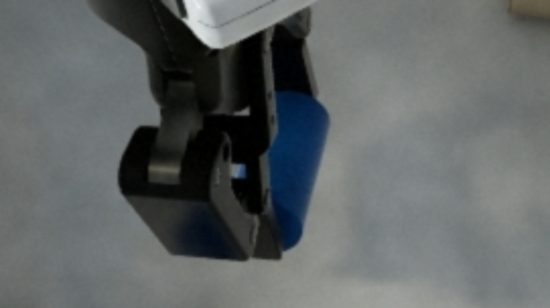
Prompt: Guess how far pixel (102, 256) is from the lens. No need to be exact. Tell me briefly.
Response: Around 50 centimetres.

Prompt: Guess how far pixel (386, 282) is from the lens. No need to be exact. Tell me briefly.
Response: Around 49 centimetres.

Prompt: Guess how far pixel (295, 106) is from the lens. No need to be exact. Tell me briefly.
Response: Around 48 centimetres.

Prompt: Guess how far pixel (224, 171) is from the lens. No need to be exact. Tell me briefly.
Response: Around 37 centimetres.

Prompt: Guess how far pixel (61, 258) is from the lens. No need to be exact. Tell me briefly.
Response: Around 50 centimetres.

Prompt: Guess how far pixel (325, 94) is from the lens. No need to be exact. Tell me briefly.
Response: Around 55 centimetres.

